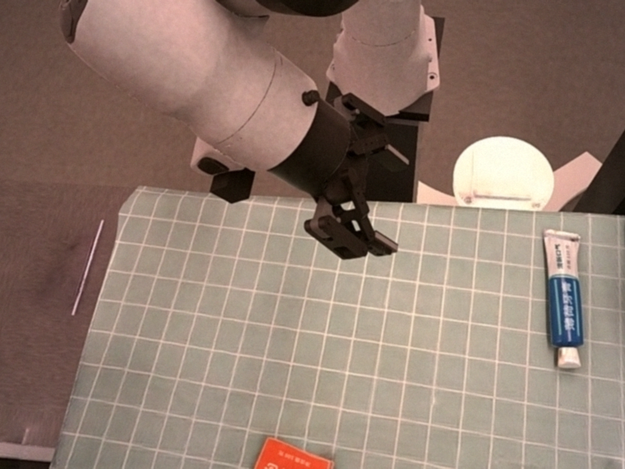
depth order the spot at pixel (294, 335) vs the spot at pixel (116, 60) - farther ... the spot at pixel (294, 335)
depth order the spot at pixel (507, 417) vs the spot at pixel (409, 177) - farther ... the spot at pixel (409, 177)
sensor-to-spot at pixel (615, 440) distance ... 687 mm
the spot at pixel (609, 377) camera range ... 717 mm
